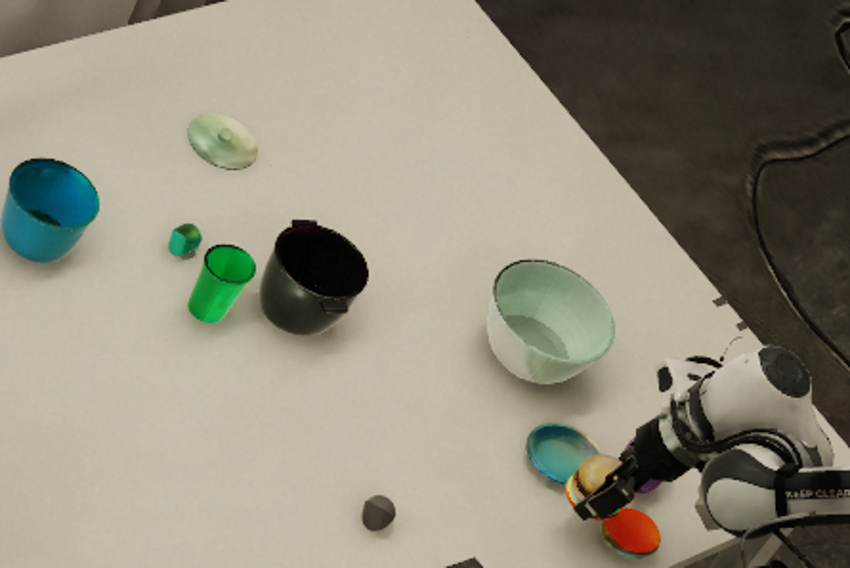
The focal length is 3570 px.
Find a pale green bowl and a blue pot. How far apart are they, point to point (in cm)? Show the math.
Pale green bowl: pixel (528, 306), depth ~ 443.2 cm
Blue pot: pixel (56, 213), depth ~ 420.0 cm
Difference across the image ~ 55.7 cm
Depth difference = 443.2 - 420.0 = 23.2 cm
Straight-line distance = sqrt(difference across the image**2 + depth difference**2) = sqrt(55.7**2 + 23.2**2) = 60.3 cm
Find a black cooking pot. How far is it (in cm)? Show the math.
Position in the image: (319, 285)
Edge pixels: (278, 327), (339, 234)
Apparent size = sqrt((339 - 278)**2 + (327 - 234)**2) = 111 px
True size ~ 13.8 cm
Distance from the camera = focal length * true size / apparent size = 3570 * 13.8 / 111 = 443.8 cm
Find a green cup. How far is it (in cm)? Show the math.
Position in the image: (216, 287)
Edge pixels: (195, 316), (240, 248)
Apparent size = sqrt((240 - 195)**2 + (316 - 248)**2) = 82 px
True size ~ 9.7 cm
Distance from the camera = focal length * true size / apparent size = 3570 * 9.7 / 82 = 422.3 cm
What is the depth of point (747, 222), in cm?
600.6
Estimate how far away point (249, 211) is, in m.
4.35
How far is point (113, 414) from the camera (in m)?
4.06
